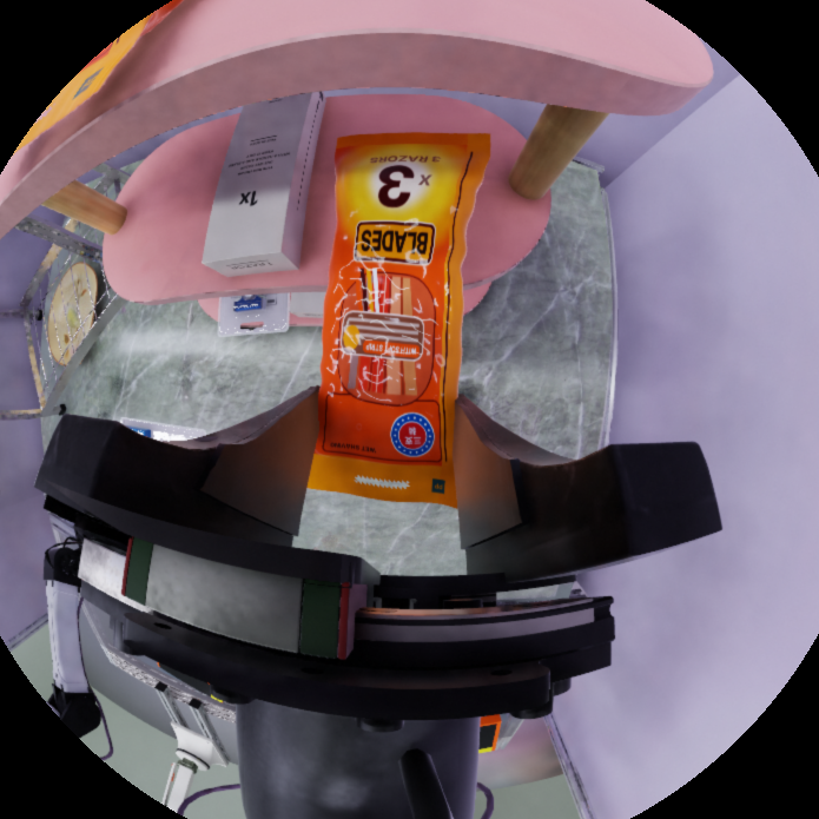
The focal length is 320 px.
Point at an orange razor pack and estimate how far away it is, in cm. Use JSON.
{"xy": [400, 224], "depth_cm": 11.8}
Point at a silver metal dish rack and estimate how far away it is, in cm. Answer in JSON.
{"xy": [107, 315], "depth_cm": 31.3}
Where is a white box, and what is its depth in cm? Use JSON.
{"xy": [275, 144], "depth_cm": 14.9}
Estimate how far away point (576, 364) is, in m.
0.391
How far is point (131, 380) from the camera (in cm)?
38.5
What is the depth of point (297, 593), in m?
0.027
